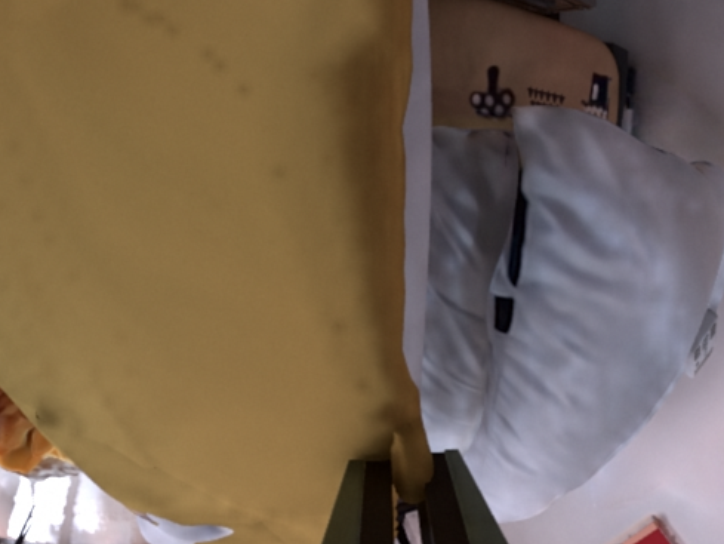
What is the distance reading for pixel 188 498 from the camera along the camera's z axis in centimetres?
18.8

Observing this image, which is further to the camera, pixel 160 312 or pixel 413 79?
pixel 413 79

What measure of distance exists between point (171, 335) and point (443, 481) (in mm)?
76

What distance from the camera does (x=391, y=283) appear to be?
0.059m

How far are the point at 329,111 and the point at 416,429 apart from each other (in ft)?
0.241

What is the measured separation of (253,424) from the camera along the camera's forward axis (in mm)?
81

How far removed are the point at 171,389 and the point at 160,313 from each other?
0.095ft

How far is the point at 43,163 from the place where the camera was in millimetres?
45

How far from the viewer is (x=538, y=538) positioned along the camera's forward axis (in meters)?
0.976

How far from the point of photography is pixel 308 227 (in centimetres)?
5.2

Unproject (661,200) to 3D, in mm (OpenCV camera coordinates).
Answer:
(235, -64, 193)

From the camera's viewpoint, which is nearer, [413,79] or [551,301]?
[413,79]

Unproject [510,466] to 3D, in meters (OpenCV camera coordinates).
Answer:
(0.185, 0.241, 0.349)

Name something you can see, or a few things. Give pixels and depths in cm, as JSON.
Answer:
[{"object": "white pillow", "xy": [576, 352], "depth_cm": 25.9}]

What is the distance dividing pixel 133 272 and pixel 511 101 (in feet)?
2.005

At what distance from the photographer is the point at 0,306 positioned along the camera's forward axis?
99mm

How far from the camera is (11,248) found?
0.072m

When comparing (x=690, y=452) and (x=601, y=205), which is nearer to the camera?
(x=601, y=205)
